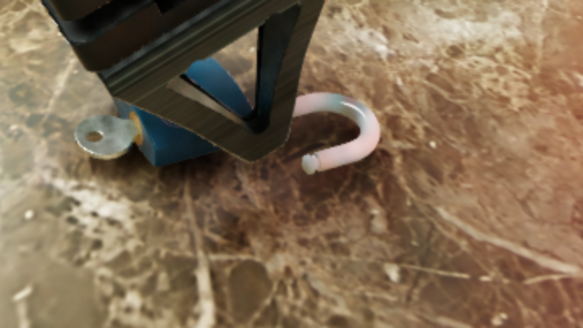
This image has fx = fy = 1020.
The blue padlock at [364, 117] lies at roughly 0.31 m from the camera.
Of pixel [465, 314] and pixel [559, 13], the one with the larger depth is pixel [559, 13].
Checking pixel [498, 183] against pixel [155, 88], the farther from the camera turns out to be pixel [498, 183].
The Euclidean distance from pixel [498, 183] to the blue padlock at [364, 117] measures 0.04 m.
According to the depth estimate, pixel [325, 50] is 0.35 m from the camera.
